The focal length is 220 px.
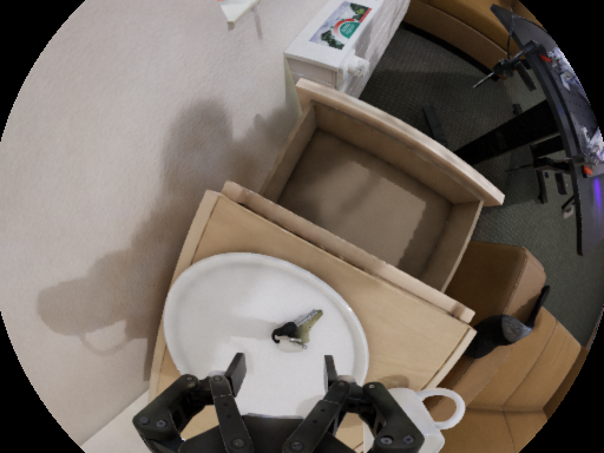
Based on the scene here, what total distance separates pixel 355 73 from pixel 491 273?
480 millimetres

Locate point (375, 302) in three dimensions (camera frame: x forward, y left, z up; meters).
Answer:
(0.217, -0.081, -0.083)

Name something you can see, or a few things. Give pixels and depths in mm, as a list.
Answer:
- keys (297, 333): 215 mm
- black sock (478, 348): 226 mm

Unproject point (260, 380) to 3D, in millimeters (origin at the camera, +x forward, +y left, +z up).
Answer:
(226, 54, -199)

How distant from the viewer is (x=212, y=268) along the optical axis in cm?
22.8

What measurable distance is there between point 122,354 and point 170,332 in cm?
25.3

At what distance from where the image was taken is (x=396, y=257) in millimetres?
380

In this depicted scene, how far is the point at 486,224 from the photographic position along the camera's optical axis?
848 mm

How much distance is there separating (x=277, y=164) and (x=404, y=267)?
0.296 m

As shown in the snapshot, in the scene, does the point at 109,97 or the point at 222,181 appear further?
the point at 222,181

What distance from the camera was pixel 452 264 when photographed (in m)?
0.287

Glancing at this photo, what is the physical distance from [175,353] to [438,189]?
51.9cm

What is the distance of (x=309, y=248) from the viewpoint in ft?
0.736

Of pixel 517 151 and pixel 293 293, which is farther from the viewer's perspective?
pixel 517 151

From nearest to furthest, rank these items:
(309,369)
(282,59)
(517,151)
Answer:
(309,369) → (282,59) → (517,151)

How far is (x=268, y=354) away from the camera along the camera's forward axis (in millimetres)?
224

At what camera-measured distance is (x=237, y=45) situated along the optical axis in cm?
23.8

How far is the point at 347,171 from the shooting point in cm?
38.7
